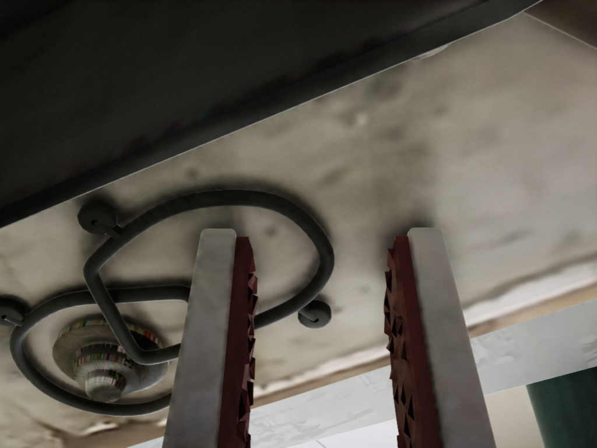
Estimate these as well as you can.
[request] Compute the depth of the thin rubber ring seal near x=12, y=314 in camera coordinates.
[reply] 127 mm
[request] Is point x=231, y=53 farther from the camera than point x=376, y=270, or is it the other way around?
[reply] point x=376, y=270
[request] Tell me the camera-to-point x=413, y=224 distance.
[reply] 115 mm
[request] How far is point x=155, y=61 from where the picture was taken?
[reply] 66 mm
